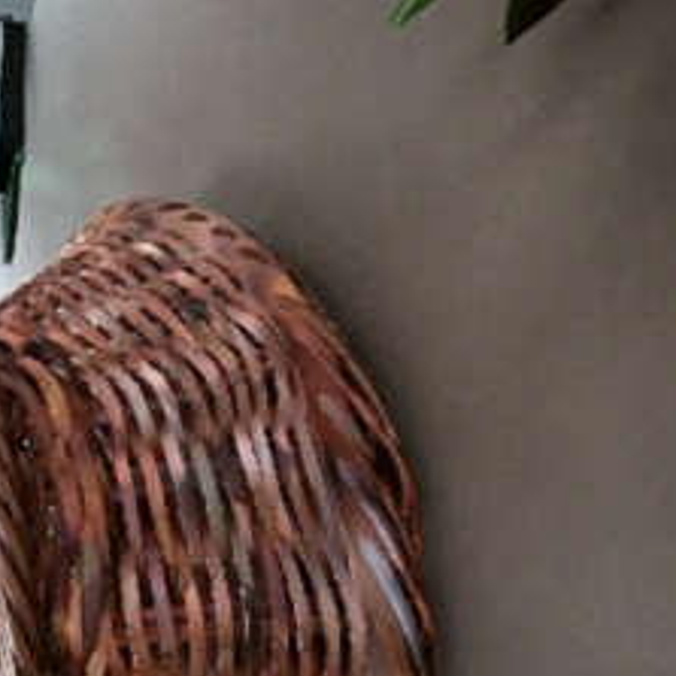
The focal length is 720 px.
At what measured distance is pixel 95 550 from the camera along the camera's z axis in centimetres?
11.9

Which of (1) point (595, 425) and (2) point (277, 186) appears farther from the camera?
(2) point (277, 186)

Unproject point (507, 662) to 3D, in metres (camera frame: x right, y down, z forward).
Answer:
(0.031, 0.053, 0.111)

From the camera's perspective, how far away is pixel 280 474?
13.7 centimetres

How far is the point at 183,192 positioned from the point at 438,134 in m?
0.145

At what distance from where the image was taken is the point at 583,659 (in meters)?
0.098

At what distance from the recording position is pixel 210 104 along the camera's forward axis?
0.239 m

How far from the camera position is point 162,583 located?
12.0 cm

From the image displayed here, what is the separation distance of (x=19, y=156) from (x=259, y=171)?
0.604m

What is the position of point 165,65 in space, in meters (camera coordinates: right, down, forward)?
(-0.068, -0.118, 0.285)

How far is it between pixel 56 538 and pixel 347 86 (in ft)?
0.392

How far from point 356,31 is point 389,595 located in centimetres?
12.5

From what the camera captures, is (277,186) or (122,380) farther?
(277,186)

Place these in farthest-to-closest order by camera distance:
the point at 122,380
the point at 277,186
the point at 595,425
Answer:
the point at 277,186, the point at 122,380, the point at 595,425

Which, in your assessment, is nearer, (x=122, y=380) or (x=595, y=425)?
(x=595, y=425)

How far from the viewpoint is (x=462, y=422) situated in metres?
0.128

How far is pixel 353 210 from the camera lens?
0.162m

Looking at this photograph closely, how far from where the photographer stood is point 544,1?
0.096 meters

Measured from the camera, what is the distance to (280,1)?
195 mm

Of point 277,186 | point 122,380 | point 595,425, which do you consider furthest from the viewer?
point 277,186

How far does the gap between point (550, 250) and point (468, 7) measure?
5.2cm

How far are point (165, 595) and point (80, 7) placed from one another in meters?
0.479

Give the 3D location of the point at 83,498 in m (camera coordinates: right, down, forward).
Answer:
(-0.047, 0.029, 0.123)
